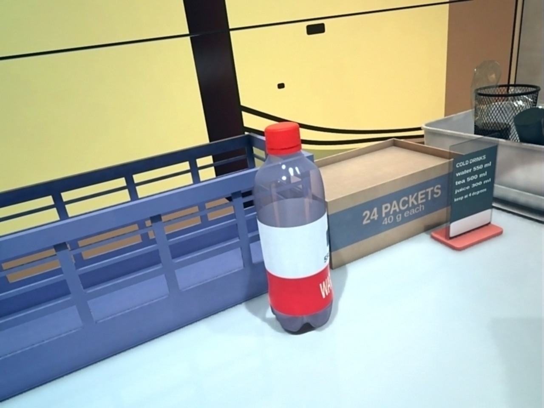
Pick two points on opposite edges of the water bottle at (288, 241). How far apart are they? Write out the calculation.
Real size ≈ 6.0 cm
Endpoints: (261, 244), (328, 237)
Size in the image = √((328 - 261)² + (244 - 237)²) = 67 px
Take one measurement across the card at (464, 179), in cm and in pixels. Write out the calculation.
Real size ≈ 12.9 cm
Endpoints: (463, 142), (467, 247)
Size in the image = √((467 - 463)² + (247 - 142)²) = 105 px
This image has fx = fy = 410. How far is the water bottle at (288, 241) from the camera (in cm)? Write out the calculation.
Distance from the camera = focal length · real size / size in the image = 410 · 6.0 / 67 = 36.7 cm
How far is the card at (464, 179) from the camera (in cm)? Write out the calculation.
Distance from the camera = focal length · real size / size in the image = 410 · 12.9 / 105 = 50.4 cm
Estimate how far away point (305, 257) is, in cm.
35.6
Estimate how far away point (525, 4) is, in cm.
77.0
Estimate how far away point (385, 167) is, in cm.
57.3
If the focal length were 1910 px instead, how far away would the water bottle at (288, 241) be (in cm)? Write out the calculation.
Distance from the camera = focal length · real size / size in the image = 1910 · 6.0 / 67 = 171.0 cm
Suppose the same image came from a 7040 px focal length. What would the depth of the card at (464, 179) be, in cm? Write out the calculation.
Distance from the camera = focal length · real size / size in the image = 7040 · 12.9 / 105 = 864.9 cm
